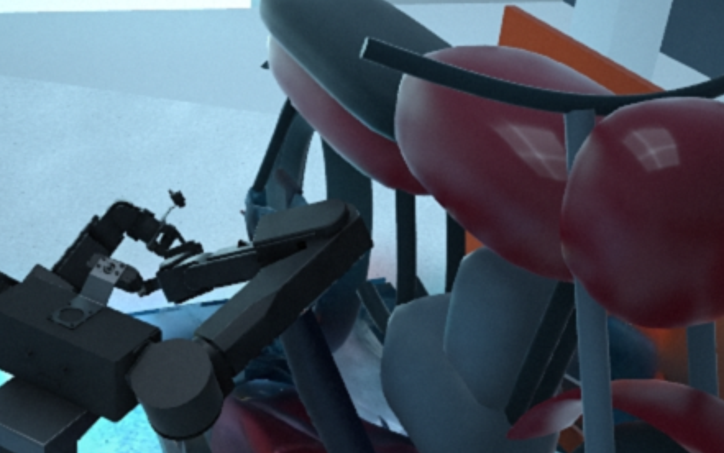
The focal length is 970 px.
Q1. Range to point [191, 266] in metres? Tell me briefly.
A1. That's 1.7 meters.

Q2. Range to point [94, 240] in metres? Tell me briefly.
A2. That's 2.0 meters.

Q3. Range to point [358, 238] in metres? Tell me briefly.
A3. That's 1.6 meters.

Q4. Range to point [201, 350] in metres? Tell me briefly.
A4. That's 1.5 meters.

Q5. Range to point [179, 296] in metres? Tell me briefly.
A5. That's 1.7 meters.

